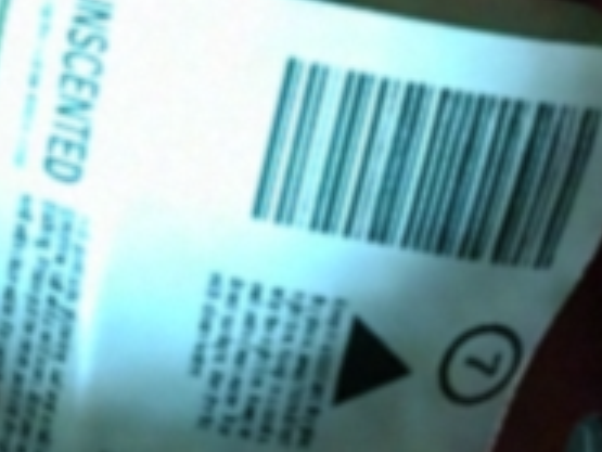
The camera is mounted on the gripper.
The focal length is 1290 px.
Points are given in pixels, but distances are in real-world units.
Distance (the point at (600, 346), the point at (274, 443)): 3 inches.
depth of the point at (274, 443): 4 inches.
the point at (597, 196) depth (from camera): 4 inches.
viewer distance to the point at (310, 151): 4 inches.
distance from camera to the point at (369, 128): 4 inches.
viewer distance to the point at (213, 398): 4 inches.
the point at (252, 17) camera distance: 4 inches.
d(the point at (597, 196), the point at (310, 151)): 1 inch.
